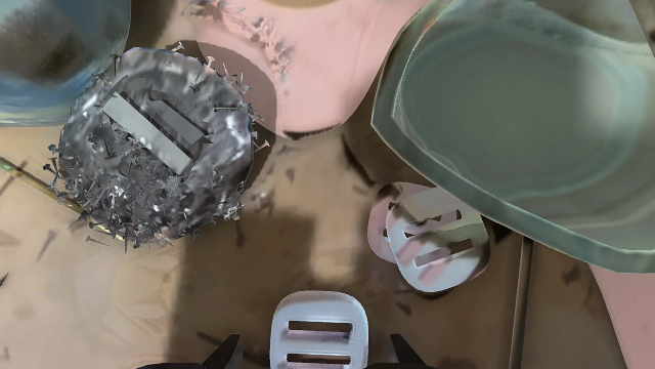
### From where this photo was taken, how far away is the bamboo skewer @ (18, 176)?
~170 millimeters

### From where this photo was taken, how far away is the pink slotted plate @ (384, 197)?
~172 millimeters

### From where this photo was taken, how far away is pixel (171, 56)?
~153 millimeters

